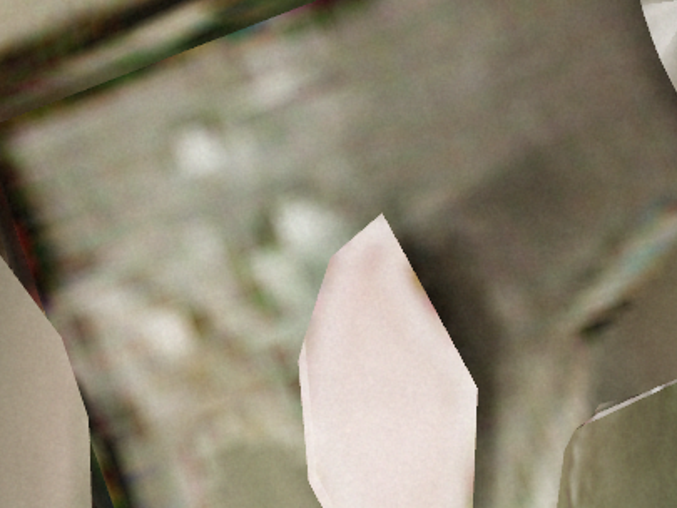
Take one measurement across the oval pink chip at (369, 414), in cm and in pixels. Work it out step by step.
True span ~ 1.3 cm
Edges: (304, 420), (476, 405)
Span in the image = sqrt((476 - 304)**2 + (420 - 405)**2) = 173 px
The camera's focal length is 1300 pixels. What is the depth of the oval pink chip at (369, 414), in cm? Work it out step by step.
Depth = focal length * true span / span in the image = 1300 * 1.3 / 173 = 9.8 cm
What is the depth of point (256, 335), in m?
0.107
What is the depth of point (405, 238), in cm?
10.8
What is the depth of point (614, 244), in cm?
10.7
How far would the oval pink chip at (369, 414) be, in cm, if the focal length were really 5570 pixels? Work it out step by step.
Depth = focal length * true span / span in the image = 5570 * 1.3 / 173 = 41.9 cm
